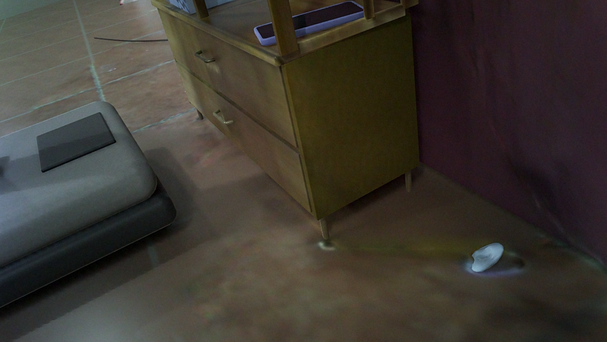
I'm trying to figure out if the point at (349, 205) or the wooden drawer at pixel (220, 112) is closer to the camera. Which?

I'd say the point at (349, 205).

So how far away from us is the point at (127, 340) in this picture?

It's roughly 78.1 cm from the lens.

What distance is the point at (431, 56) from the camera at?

83.7 cm, roughly.

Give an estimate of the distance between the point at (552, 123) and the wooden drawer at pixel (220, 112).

About 73.1 cm.

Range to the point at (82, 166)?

The point at (82, 166) sits about 90.7 cm away.

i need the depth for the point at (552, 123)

That's 65.2 cm.

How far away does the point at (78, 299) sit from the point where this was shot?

The point at (78, 299) sits about 88.9 cm away.

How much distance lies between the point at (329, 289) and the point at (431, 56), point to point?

It's about 44.4 cm.

